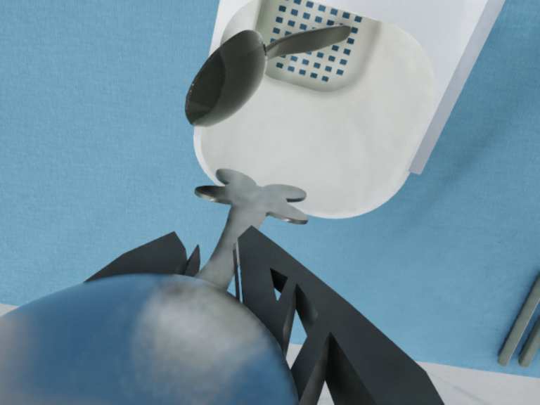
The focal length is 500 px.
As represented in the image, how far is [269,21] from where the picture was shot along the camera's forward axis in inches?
10.77

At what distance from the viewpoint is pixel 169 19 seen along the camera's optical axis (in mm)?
280

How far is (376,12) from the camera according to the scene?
0.152 m

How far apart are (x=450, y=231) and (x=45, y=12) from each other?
0.283 m

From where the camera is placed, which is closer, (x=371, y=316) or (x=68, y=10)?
(x=68, y=10)

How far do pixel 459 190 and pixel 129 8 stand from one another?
22.6 cm

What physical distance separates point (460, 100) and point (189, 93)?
0.627ft

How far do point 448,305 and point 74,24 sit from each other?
311 millimetres

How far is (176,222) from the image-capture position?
1.148 feet

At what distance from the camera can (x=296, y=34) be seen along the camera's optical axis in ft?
0.732

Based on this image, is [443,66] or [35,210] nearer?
[443,66]

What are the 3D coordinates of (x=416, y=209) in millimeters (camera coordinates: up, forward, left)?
(-5, 328, -96)

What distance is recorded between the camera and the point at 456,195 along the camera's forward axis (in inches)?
12.60

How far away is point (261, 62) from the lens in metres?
0.177

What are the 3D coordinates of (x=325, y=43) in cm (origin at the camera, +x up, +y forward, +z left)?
(8.0, 25.1, -2.8)

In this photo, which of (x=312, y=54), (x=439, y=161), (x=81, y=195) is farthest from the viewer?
(x=81, y=195)

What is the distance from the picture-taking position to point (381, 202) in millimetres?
186
